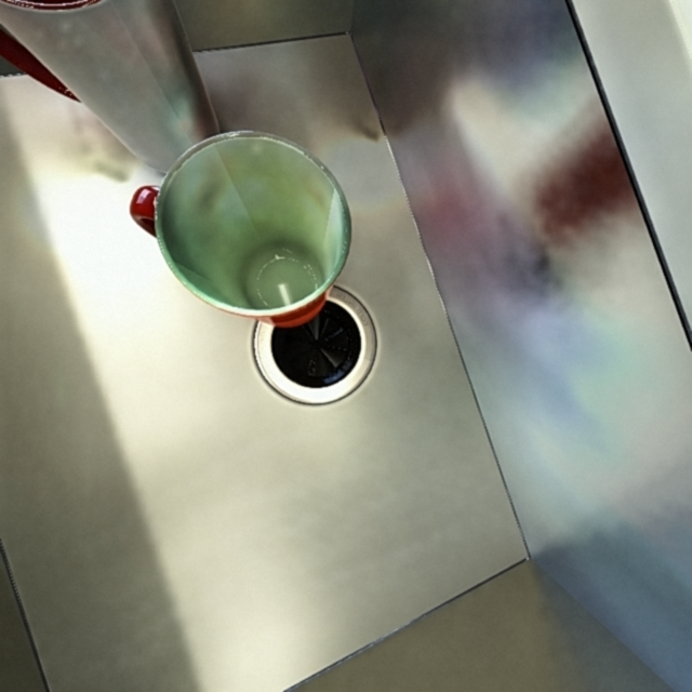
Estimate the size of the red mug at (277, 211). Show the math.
True size: about 9.1 cm
Endpoints: (183, 286), (329, 171)
Size in pixels = sqrt((329 - 183)^2 + (286 - 171)^2) = 186 px
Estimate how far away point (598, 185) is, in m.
0.097
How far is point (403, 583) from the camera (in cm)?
20.8
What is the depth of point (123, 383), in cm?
18.8
